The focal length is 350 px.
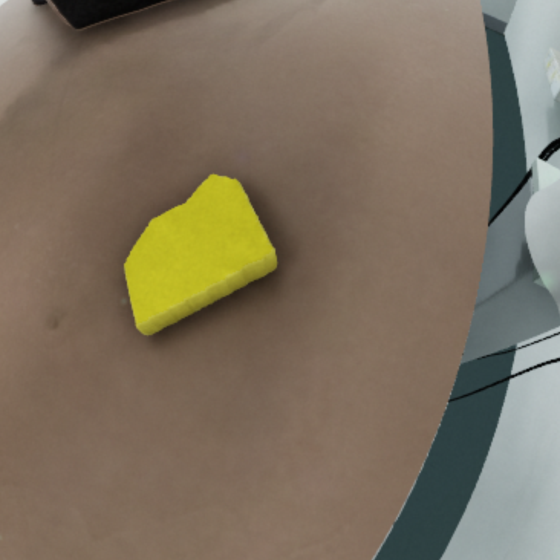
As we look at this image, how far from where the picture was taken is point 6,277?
168 millimetres

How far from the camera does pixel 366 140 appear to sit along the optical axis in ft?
0.657

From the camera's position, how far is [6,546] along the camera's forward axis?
111mm

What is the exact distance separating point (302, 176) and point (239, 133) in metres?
0.050

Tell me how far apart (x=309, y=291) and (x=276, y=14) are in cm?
26.3

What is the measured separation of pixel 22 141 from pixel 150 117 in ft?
0.375

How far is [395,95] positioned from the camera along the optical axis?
0.710 feet

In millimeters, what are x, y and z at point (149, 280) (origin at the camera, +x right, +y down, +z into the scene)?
(-58, 0, 150)

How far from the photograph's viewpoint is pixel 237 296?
16.5 centimetres

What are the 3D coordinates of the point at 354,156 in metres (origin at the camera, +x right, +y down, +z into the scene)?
(0.045, -0.071, 0.195)

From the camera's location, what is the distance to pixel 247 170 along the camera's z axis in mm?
192

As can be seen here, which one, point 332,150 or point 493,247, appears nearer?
point 332,150

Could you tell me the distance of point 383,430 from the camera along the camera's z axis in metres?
0.144

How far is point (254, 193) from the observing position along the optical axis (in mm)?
186

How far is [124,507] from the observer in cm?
12.8

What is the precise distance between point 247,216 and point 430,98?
17.1cm

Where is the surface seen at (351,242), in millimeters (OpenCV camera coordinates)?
(36, -19, 176)

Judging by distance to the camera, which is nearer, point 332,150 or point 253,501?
point 253,501

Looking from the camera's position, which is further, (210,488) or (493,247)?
(493,247)

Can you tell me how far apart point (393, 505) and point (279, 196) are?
16.3 cm

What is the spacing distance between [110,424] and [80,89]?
25.7cm

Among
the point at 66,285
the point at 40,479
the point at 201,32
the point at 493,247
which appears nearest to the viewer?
the point at 40,479

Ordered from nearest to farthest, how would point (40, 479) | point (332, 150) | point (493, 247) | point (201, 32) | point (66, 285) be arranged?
point (40, 479) → point (66, 285) → point (332, 150) → point (201, 32) → point (493, 247)
